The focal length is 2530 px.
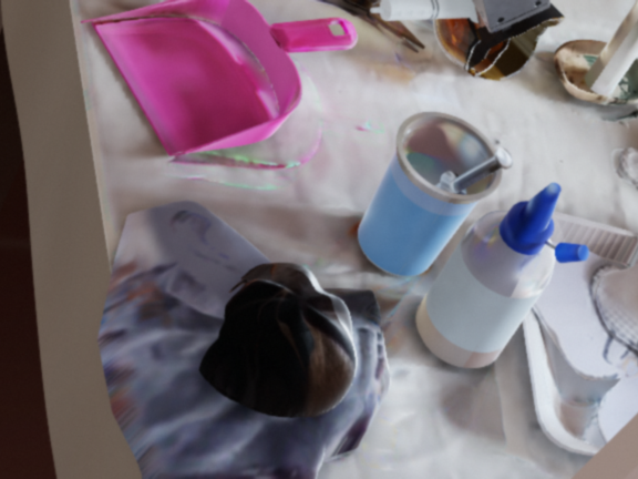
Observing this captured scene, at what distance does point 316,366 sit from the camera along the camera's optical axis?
5.009 ft

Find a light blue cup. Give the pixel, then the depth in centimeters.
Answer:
(405, 204), 164.0 centimeters

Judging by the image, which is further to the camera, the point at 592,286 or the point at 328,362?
the point at 592,286

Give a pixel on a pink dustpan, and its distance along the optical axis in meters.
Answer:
(183, 93), 1.723 meters

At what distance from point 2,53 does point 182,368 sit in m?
0.66

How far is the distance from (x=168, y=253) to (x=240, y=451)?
0.15 m

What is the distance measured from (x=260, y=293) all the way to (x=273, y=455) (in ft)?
0.32

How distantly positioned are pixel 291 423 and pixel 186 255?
0.437ft

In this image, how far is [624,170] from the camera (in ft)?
6.04

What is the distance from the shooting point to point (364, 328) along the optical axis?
1.62m

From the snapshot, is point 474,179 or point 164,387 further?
point 474,179

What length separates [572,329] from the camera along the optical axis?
1.69 meters

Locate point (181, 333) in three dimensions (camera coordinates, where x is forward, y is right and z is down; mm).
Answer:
(1559, -85, 58)

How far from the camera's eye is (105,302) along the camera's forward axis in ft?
5.18

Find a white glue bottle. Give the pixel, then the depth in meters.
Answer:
(498,291), 1.596 meters

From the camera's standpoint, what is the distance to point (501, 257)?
5.215ft

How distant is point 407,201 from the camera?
163.8 cm

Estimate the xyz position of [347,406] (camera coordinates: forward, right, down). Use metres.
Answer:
(1.575, 0.018, 0.104)

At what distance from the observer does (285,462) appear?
5.023 feet

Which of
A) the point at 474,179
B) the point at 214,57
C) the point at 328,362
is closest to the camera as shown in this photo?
the point at 328,362
